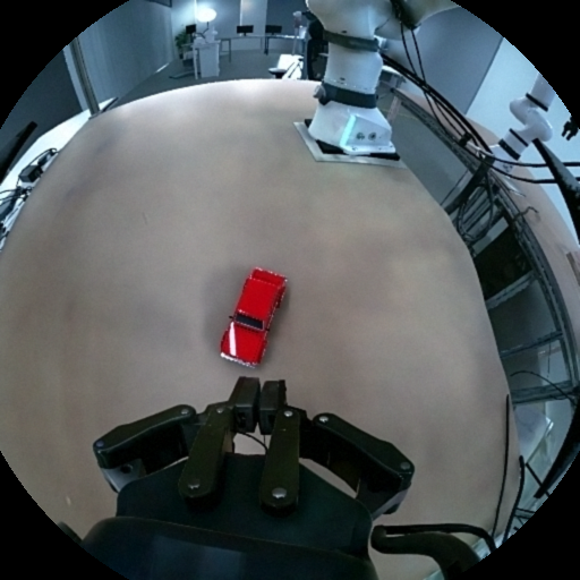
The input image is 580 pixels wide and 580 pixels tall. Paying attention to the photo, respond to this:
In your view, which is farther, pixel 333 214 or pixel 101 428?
pixel 333 214

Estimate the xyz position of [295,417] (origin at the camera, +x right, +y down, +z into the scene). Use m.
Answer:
(0.003, 0.064, 0.102)

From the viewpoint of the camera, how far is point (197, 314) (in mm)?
263

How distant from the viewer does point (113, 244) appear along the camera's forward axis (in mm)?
294

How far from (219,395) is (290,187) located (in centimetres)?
33.9

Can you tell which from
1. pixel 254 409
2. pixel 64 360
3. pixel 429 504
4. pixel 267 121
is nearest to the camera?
pixel 254 409

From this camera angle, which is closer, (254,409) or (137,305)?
(254,409)

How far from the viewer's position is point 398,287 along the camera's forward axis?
1.006ft

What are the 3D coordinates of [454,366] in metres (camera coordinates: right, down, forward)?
(0.242, 0.112, 0.262)

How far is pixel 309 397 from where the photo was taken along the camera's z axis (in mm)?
236

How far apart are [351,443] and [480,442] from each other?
34.7cm

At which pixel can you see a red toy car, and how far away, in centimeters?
[248,334], 23.1 centimeters

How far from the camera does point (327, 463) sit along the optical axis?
90mm

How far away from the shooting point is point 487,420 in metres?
0.224

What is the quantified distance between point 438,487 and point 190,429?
342 mm

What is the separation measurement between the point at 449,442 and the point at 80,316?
22.14 inches

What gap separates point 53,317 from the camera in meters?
0.228

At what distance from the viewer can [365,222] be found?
353mm
